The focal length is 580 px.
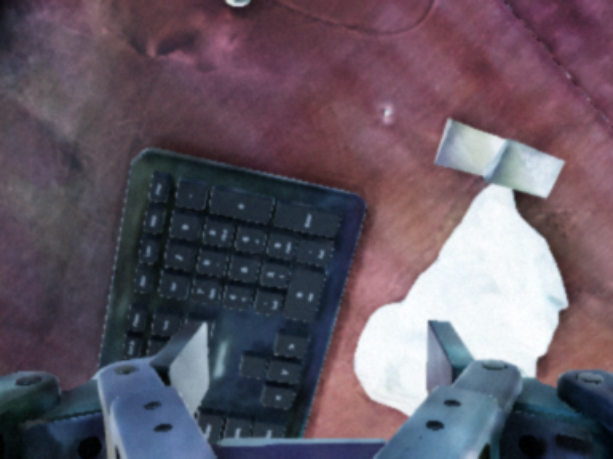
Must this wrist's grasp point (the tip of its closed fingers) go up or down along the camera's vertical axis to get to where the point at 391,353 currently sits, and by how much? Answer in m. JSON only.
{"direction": "down", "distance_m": 0.044}

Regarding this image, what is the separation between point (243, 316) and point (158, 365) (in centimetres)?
22.7

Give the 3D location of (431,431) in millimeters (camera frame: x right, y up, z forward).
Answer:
(19, -31, 87)

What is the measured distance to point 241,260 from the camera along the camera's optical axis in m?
0.345

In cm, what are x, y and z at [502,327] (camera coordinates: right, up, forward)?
(12.6, -6.3, 36.6)

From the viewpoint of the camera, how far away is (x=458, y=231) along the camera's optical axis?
35.5 centimetres

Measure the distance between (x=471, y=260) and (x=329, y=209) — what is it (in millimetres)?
97

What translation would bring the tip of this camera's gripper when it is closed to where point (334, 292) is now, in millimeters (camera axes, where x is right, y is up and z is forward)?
(14, -3, 185)

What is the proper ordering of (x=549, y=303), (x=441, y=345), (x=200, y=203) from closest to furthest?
(x=441, y=345), (x=200, y=203), (x=549, y=303)

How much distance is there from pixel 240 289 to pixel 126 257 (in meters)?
0.069

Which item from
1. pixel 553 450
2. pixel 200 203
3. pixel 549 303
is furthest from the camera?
pixel 549 303

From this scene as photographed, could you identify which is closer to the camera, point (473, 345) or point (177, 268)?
point (177, 268)

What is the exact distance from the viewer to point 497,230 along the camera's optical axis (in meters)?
0.349

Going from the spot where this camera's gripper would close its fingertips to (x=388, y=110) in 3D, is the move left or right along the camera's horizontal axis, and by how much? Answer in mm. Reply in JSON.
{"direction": "right", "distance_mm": 45}

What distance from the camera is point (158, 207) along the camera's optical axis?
0.333 meters

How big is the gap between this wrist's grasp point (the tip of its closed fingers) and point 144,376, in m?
0.066

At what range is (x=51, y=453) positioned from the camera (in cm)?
11.8

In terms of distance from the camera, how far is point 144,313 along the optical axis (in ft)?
1.150

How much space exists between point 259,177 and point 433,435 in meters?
0.262

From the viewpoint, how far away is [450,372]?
13.1 centimetres

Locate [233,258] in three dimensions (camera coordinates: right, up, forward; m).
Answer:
(-0.043, -0.018, 0.344)

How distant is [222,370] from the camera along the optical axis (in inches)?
14.61

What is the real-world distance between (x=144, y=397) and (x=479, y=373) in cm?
6.6

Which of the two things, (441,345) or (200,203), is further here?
(200,203)

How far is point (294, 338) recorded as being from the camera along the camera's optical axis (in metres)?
0.363

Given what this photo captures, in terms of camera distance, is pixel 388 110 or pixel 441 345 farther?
pixel 388 110

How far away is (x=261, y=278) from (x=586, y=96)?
22.3 cm
